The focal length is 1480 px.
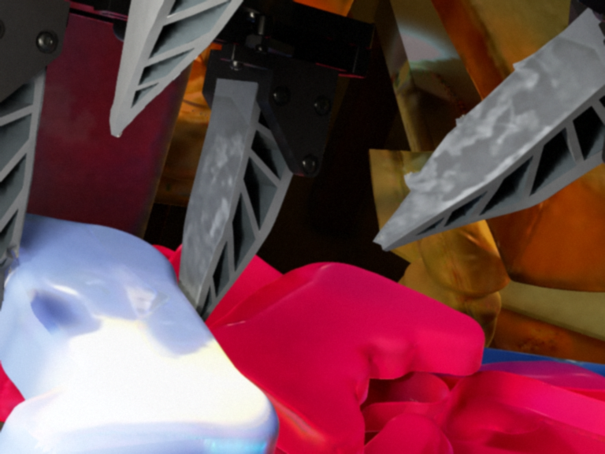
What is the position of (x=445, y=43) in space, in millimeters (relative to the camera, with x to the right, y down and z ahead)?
(140, -180, 1447)

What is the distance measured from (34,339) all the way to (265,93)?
0.10 metres

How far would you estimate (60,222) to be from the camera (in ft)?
1.43

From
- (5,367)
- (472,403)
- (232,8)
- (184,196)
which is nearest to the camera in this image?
(232,8)

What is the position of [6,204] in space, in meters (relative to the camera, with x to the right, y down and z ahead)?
(-0.078, -0.006, 0.389)

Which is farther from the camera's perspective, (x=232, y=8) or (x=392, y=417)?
(x=392, y=417)

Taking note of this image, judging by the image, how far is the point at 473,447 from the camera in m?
0.59

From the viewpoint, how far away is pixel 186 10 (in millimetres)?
301

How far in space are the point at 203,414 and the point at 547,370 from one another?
1.125 feet

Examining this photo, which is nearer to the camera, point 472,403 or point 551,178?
point 551,178

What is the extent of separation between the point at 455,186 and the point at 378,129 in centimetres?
120.3

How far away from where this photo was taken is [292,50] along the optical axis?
416 millimetres

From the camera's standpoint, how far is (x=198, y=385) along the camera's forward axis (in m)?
0.38

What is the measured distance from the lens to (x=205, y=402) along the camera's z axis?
1.214 feet

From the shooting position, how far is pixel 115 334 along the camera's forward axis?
38.4 cm

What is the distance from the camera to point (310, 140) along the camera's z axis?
430 mm

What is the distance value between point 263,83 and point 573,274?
454mm

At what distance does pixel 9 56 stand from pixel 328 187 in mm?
1234

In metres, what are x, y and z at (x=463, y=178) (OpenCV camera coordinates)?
(0.040, -0.012, 0.363)

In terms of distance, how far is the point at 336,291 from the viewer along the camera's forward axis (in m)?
0.61

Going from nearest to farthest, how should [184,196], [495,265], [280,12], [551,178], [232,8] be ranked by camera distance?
1. [232,8]
2. [551,178]
3. [280,12]
4. [495,265]
5. [184,196]

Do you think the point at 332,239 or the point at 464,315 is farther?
the point at 332,239

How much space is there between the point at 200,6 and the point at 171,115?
0.37m
